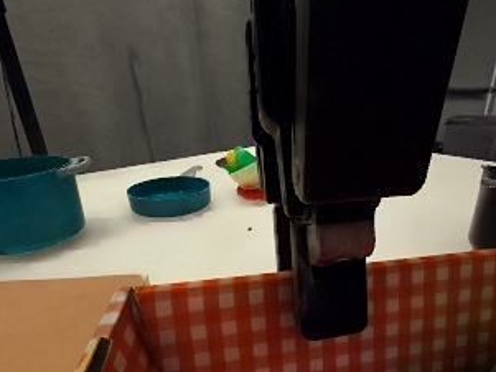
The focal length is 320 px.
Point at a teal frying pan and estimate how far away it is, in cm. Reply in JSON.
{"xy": [162, 193], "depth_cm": 50.7}
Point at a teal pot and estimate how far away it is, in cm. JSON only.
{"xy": [7, 196], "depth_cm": 30.5}
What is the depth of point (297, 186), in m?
0.071
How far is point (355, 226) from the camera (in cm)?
8.1
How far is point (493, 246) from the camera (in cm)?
28.0
